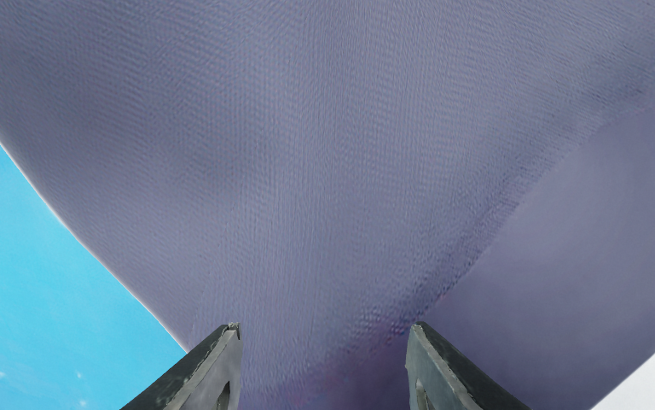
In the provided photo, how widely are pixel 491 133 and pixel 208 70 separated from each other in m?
0.145

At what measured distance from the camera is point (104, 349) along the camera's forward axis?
77.9 centimetres

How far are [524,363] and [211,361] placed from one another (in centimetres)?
16.4

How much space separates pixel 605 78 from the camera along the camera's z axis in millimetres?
183

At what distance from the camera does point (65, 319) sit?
0.781m

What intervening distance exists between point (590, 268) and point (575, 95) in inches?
3.65

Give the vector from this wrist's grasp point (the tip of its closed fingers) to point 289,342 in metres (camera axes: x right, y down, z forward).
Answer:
(-0.017, 0.027, 0.066)

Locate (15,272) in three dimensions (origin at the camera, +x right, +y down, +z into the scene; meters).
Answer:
(-0.726, 0.158, 0.783)

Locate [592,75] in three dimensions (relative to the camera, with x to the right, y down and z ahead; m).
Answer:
(0.143, -0.070, 0.182)

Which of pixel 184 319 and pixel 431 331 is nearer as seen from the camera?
pixel 431 331

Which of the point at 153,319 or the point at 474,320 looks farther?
the point at 153,319

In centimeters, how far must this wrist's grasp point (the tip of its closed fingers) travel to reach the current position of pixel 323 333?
7.0

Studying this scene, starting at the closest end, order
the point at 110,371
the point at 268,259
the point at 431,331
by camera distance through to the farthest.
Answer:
the point at 431,331 → the point at 268,259 → the point at 110,371

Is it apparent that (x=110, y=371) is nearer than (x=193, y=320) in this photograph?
No

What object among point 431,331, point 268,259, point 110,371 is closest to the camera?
point 431,331

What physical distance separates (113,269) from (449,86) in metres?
0.198

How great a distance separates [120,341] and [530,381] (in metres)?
0.873

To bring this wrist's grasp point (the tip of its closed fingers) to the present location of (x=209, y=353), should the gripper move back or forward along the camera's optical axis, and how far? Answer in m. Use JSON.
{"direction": "back", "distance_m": 0.018}

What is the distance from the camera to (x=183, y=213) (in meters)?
0.163

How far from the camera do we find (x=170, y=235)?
0.165 meters

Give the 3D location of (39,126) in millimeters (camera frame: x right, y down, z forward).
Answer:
(-144, -39, 168)

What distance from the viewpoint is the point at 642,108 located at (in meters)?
0.183

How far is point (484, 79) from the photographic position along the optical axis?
0.564ft

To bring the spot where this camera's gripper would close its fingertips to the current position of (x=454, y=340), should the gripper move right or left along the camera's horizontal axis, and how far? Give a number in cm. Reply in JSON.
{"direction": "right", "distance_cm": 6.4}

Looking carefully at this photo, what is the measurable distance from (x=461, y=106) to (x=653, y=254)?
0.124 meters

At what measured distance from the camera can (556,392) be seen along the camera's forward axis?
0.166 m

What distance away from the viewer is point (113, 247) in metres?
0.173
